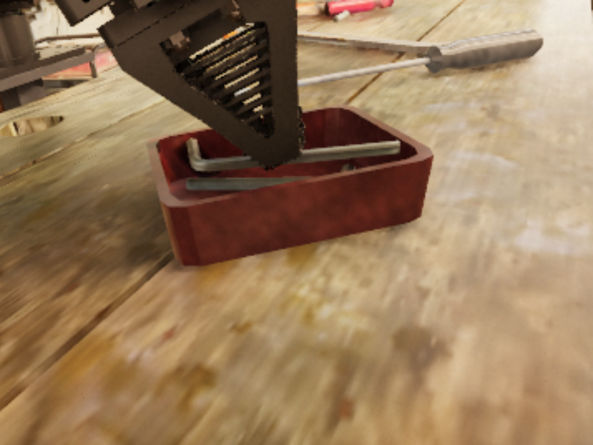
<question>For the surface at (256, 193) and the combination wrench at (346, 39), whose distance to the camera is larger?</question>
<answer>The combination wrench at (346, 39)</answer>
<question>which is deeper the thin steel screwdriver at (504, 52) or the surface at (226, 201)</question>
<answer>The thin steel screwdriver at (504, 52)</answer>
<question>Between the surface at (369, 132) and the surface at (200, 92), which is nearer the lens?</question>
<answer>The surface at (200, 92)</answer>
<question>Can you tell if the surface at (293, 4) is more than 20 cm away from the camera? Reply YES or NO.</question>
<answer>NO</answer>
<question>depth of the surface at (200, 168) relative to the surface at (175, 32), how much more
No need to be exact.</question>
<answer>Approx. 5 cm</answer>
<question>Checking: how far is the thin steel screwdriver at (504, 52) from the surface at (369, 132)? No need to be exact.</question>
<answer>Approx. 22 cm</answer>
